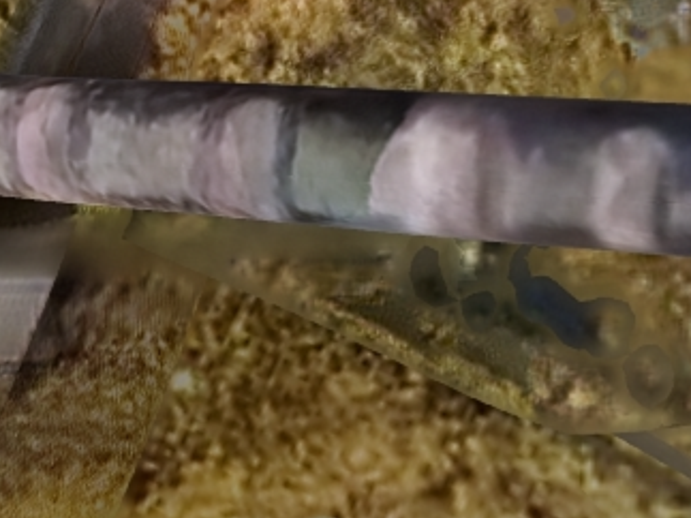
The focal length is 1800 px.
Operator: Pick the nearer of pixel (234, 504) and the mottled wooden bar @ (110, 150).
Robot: the mottled wooden bar @ (110, 150)
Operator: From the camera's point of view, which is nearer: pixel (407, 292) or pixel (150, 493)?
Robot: pixel (407, 292)
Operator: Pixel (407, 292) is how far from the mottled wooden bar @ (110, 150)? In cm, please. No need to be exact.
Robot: around 10 centimeters
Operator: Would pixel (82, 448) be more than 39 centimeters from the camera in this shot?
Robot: yep
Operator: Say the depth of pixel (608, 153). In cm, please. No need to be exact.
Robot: around 41 centimeters
